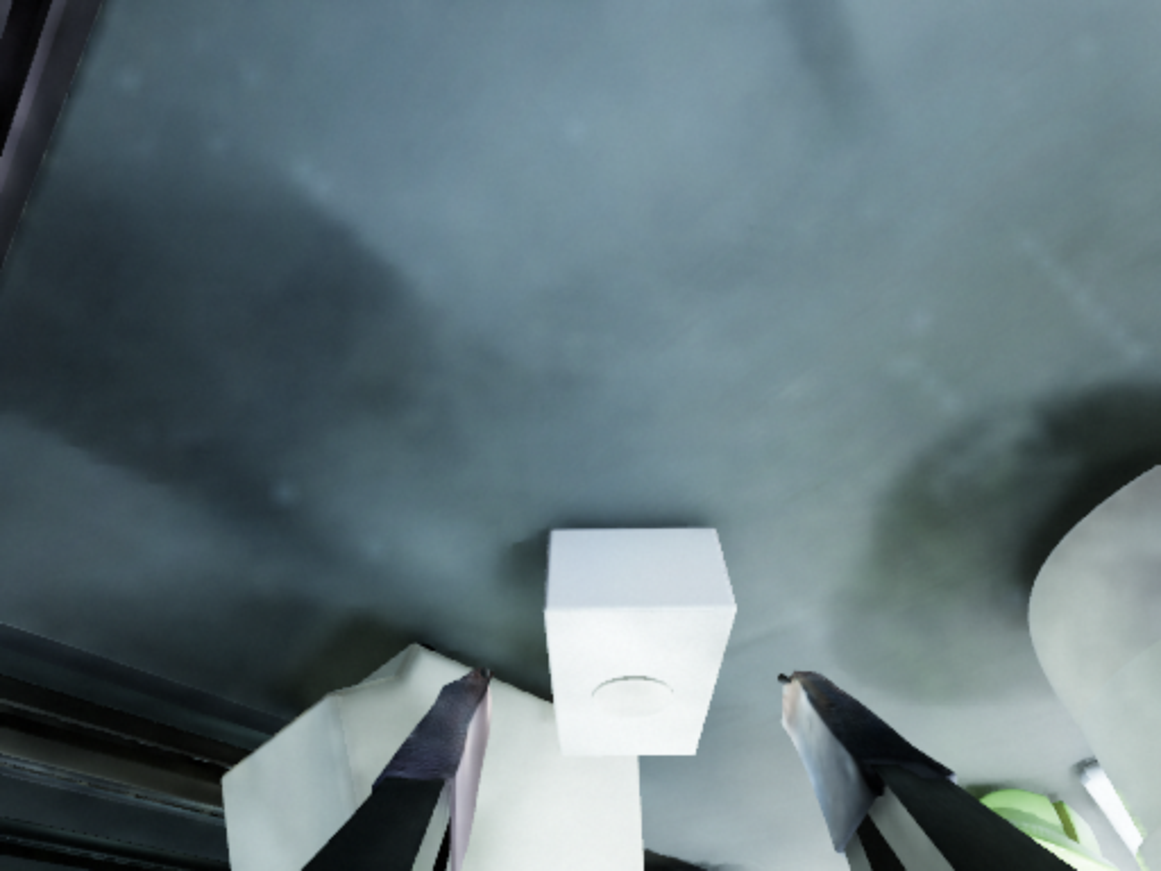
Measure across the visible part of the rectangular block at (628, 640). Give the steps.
Physical span ~ 3.8 cm
Opposite edges: (547, 640), (727, 640)
Span in pixels = 727 - 547 = 180 px
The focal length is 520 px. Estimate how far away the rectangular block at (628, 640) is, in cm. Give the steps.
Distance from the camera = focal length * physical span / span in pixels = 520 * 3.8 / 180 = 11.0 cm
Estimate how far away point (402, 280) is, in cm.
8.4
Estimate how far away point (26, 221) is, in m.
0.079
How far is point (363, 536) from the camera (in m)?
0.123
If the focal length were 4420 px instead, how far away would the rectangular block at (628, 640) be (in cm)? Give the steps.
Distance from the camera = focal length * physical span / span in pixels = 4420 * 3.8 / 180 = 93.3 cm
